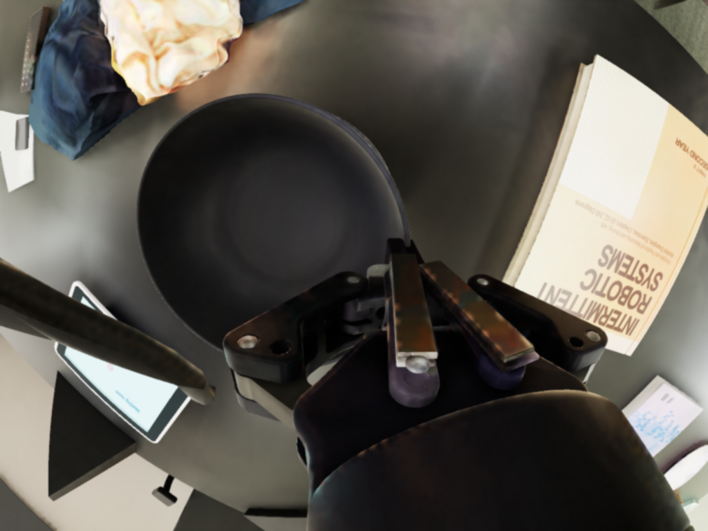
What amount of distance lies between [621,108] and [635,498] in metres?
0.30

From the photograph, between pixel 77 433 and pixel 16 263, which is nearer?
pixel 16 263

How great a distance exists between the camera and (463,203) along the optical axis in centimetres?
29.3

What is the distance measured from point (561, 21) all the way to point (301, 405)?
34.8 cm

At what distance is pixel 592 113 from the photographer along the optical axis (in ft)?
0.66

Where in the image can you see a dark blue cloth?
(73, 90)

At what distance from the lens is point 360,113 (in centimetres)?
27.6

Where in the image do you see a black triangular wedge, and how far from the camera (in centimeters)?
[75,449], 51.3 centimeters

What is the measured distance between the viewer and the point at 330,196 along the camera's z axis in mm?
216

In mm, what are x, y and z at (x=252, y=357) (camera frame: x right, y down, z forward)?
(-27, 24, 82)

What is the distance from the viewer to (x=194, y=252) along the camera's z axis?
0.754 ft

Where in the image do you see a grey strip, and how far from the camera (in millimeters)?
[28,86], 289 millimeters

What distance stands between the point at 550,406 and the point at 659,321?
1.465ft

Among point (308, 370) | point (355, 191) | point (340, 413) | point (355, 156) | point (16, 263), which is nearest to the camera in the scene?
point (340, 413)

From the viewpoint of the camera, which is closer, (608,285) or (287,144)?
(287,144)

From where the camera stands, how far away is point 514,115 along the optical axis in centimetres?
25.1

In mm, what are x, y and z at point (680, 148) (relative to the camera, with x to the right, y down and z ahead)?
(299, -107, 187)

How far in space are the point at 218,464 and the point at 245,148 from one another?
2.173 feet

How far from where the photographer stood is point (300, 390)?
0.08m

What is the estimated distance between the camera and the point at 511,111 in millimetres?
250
